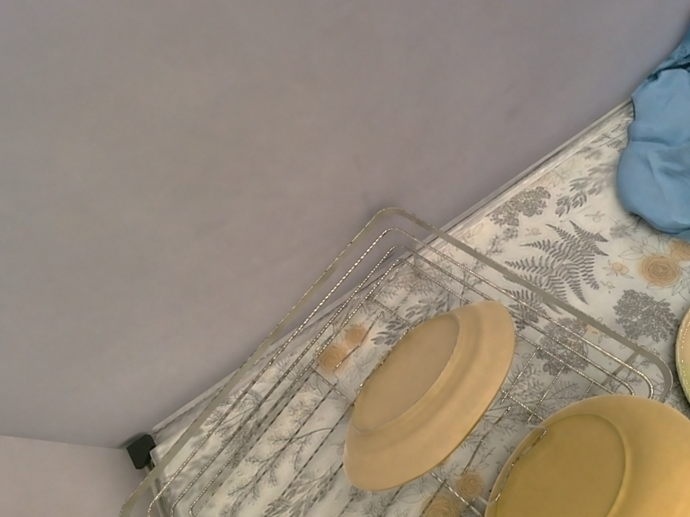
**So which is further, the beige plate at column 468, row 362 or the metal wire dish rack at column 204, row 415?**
the metal wire dish rack

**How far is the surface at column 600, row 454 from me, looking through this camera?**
305 mm

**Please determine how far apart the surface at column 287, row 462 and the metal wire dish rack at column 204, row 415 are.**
125 mm

